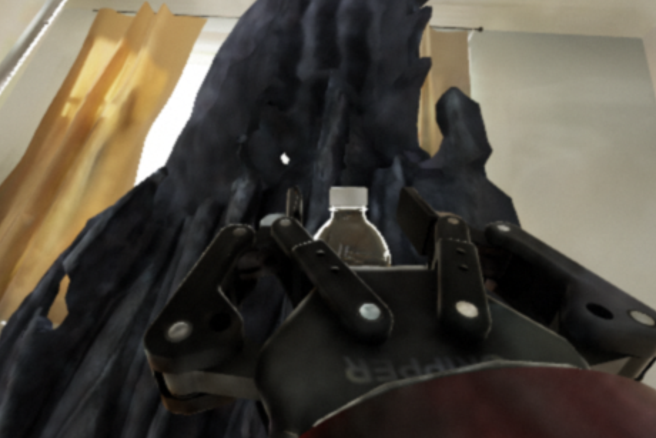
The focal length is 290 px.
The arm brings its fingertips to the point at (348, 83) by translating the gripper three centimetres to the right, five centimetres up and nineteen centimetres forward.
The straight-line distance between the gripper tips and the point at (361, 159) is fourteen centimetres.
